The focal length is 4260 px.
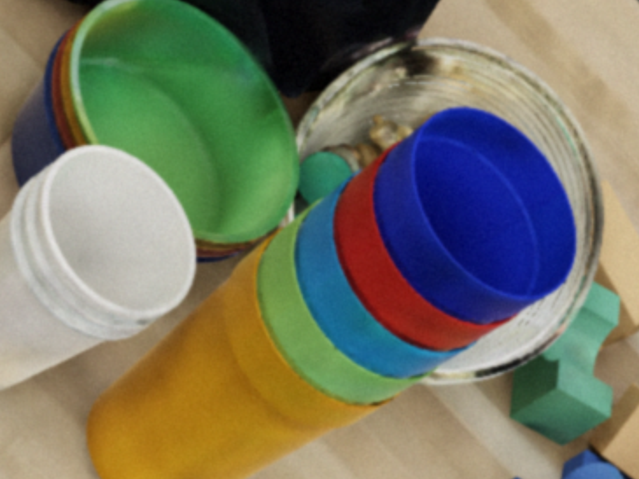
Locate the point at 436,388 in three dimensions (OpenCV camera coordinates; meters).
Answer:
(0.057, 0.073, 2.077)

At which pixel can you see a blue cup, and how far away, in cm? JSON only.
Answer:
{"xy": [403, 360], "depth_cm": 178.5}

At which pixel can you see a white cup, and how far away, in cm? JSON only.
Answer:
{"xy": [49, 291], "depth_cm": 181.5}

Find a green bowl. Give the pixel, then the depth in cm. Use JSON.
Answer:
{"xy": [139, 67], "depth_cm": 200.1}

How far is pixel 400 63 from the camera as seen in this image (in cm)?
209.2

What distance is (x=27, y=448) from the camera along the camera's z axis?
1.894 meters

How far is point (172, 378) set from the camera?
186.0 cm

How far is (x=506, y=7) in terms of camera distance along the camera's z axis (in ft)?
7.344

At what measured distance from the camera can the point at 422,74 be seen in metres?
2.110

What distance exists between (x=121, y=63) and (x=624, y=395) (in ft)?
1.045

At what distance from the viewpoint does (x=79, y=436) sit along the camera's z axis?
1917 millimetres

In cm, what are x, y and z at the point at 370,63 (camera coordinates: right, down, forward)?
(2.5, -8.5, 206.5)

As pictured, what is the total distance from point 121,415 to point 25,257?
0.109 m

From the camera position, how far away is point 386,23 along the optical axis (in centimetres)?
205.5

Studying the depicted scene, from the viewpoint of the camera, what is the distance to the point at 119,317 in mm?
1820

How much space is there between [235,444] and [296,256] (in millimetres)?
104
